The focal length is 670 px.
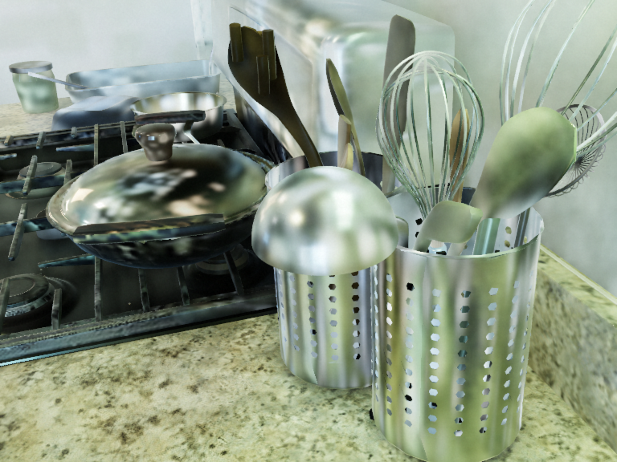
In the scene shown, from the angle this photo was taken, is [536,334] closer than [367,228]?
No

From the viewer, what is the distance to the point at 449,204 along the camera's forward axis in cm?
40.2

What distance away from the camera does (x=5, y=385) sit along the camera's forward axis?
0.623 meters

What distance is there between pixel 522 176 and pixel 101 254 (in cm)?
49.8

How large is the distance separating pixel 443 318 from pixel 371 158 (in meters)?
0.207

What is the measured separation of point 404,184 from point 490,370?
143 mm

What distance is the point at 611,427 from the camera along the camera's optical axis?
50.6 cm

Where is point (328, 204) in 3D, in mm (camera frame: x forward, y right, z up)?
(370, 11, 14)

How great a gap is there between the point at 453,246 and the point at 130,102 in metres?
1.122

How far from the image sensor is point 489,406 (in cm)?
48.0

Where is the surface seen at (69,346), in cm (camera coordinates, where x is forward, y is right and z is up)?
(66.9, -23.8, -11.5)

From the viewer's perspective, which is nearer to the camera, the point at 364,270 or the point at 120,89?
the point at 364,270

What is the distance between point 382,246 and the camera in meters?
0.377

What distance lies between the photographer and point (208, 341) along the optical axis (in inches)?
26.42

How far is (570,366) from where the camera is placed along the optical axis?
1.786 ft

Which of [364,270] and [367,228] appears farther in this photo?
[364,270]

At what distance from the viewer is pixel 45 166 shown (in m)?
1.178
